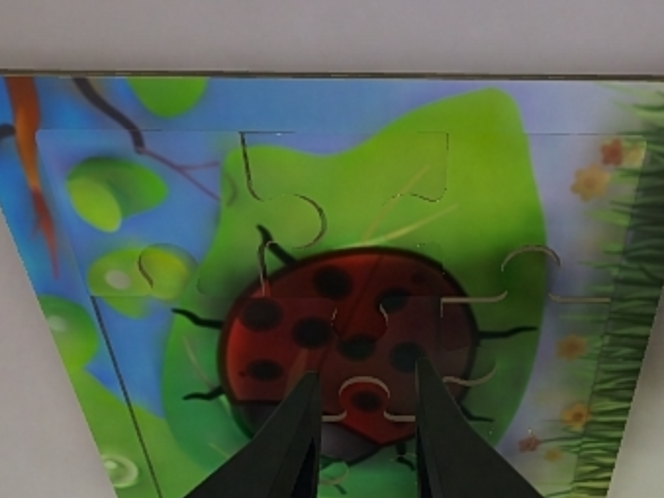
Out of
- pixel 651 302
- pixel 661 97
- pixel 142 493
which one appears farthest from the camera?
pixel 142 493

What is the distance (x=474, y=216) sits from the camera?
0.146 meters

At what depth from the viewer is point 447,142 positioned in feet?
0.451

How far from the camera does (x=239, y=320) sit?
0.553ft

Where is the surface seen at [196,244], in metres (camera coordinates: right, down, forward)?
(-0.030, -0.001, 0.155)

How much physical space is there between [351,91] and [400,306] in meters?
0.056

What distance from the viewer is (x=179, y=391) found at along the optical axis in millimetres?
183

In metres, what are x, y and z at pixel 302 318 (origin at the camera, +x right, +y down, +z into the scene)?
(-0.007, 0.017, 0.167)

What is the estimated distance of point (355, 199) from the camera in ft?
0.478

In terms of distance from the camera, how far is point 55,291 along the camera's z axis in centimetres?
16.5

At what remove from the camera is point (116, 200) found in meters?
0.150

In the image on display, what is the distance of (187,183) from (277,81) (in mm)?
31

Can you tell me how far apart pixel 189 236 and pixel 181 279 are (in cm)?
1.4

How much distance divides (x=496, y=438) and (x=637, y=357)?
0.045 meters

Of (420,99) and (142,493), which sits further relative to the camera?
(142,493)

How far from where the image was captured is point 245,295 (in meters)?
0.162

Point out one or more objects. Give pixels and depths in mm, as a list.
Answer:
- ladybug puzzle board (190,377): 180 mm
